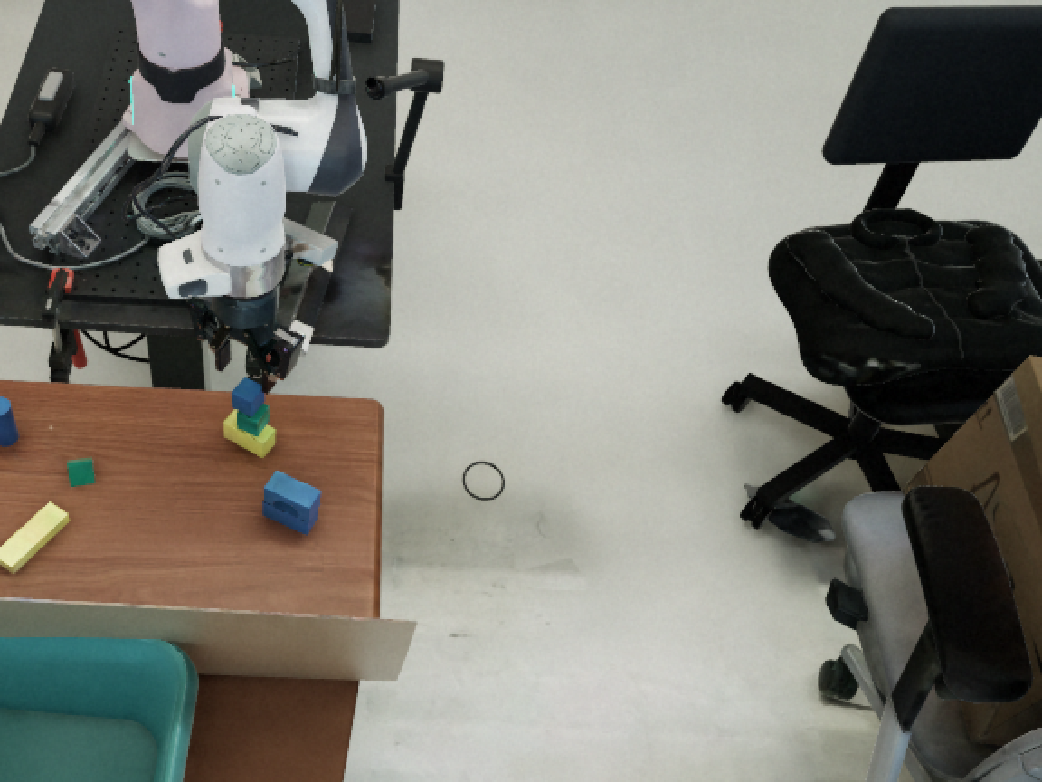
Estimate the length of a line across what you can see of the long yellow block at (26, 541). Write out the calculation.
Real size ≈ 9.2 cm
Opposite edges: (2, 565), (61, 509)
Size in pixels = √((61 - 2)² + (565 - 509)²) = 81 px
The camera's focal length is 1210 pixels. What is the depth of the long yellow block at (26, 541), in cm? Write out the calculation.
Depth = focal length × real size / size in pixels = 1210 × 9.2 / 81 = 137.4 cm
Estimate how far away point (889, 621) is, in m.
1.608
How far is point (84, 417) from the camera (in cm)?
151.6
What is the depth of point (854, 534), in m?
1.703
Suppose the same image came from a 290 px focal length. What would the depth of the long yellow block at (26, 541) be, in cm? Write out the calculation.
Depth = focal length × real size / size in pixels = 290 × 9.2 / 81 = 32.9 cm
